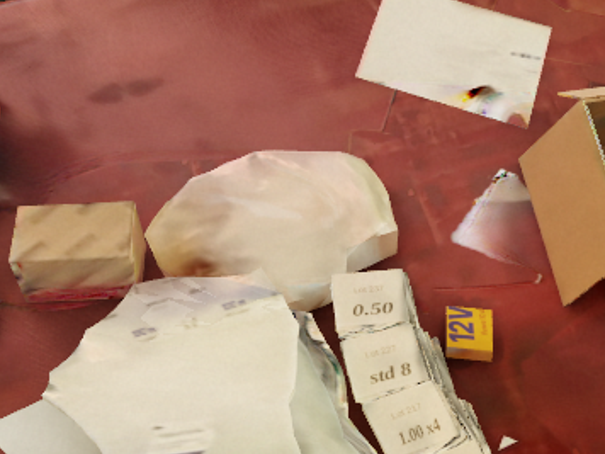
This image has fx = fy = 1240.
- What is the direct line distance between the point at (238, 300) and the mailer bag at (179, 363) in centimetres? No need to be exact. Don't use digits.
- Eleven centimetres
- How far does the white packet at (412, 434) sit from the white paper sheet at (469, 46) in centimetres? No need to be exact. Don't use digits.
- Seventy-two centimetres
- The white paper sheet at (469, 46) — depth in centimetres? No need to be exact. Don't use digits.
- One hundred ninety-one centimetres
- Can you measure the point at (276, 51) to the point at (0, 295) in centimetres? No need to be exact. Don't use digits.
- Fifty-seven centimetres
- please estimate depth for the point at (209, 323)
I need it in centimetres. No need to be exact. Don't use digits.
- One hundred forty-seven centimetres
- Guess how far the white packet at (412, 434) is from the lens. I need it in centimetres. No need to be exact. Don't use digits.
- One hundred forty-three centimetres
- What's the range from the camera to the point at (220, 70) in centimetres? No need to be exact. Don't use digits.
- One hundred ninety-one centimetres
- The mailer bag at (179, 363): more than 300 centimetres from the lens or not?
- Nope
